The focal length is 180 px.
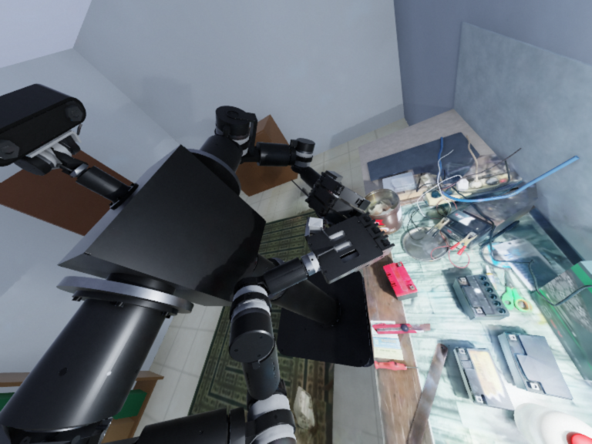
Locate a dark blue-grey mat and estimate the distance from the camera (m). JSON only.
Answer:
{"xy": [421, 162], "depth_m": 0.924}

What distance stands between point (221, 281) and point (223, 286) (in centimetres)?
1.4

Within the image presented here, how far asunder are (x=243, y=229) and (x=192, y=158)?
231mm

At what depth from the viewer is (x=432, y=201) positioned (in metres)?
0.782

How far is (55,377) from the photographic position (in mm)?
240

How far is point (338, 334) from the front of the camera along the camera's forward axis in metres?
1.017

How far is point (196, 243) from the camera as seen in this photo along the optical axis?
40.7cm

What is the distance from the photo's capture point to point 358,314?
1023 mm

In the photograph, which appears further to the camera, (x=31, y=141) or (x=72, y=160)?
(x=72, y=160)

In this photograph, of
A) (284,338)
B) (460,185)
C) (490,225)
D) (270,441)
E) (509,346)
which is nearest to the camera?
(270,441)

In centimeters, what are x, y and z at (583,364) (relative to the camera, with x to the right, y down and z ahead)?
(65.9, 32.6, 40.3)

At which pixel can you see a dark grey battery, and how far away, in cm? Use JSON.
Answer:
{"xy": [531, 364], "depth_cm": 40.9}

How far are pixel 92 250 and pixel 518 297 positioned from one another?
102.3 centimetres

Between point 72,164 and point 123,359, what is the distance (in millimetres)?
350

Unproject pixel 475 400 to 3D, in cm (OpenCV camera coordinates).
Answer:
(43.4, 43.2, 42.6)

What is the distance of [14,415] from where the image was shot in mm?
218

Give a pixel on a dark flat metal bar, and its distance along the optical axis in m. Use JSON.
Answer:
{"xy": [424, 410], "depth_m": 0.501}

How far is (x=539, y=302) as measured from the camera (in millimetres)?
494

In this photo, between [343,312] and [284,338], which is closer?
[343,312]

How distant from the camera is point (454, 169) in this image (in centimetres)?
81.1
